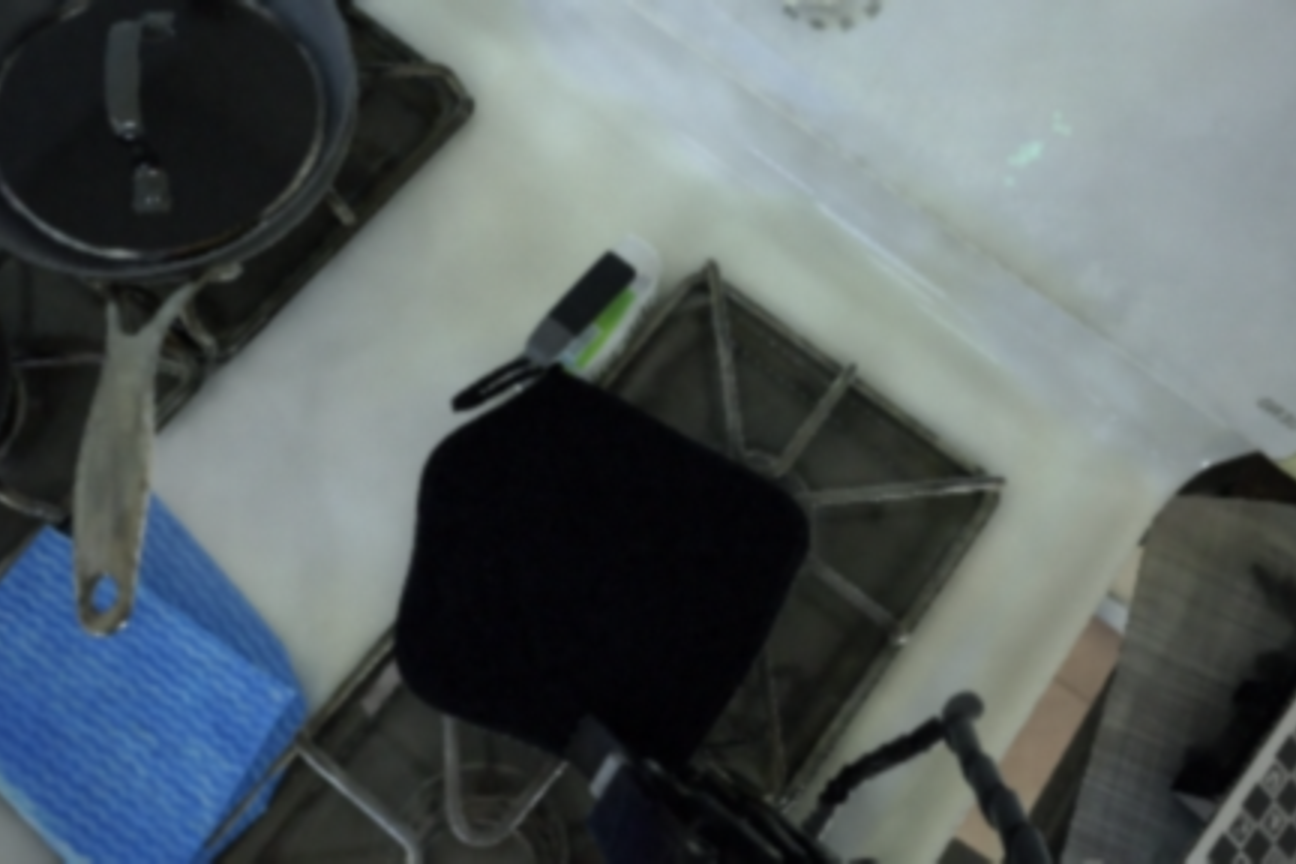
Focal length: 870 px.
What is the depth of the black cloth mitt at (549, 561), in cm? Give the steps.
Real size ≈ 17.4 cm
Edges: (417, 495), (752, 663)
Size in pixels = √((752 - 417)² + (663 - 495)²) = 375 px
Depth = focal length × real size / size in pixels = 870 × 17.4 / 375 = 40.4 cm
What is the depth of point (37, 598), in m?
0.45
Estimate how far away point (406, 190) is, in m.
0.52
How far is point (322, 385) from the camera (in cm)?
49.0
